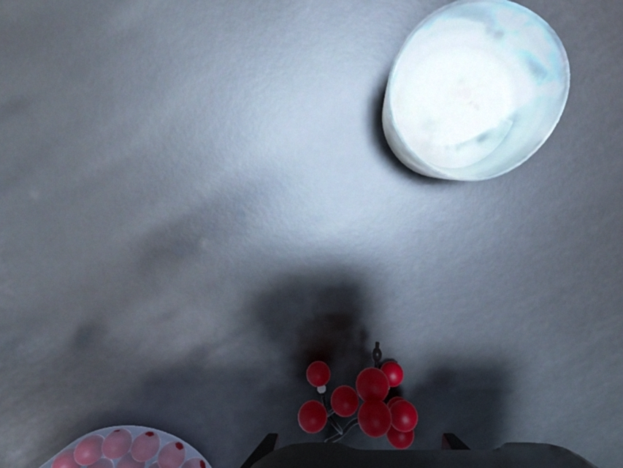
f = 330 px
Input: What's the z-distance of the small white cup seen at <495, 109> from the camera (cm)?
Output: 12.8 cm
Input: Give me the direct distance from the spot at pixel <166, 179> to the spot at pixel <152, 363>. Use cm.
Output: 9.3 cm
Input: Find the depth of the spot at pixel <471, 80>. Use cm.
Output: 12.6 cm
Input: Work out how far the spot at pixel <272, 382> is from the camera's viewpoint. Use cm.
Output: 17.5 cm
Input: Along the viewing direction, how far away is the spot at pixel <456, 216> (cm)?
Output: 15.6 cm
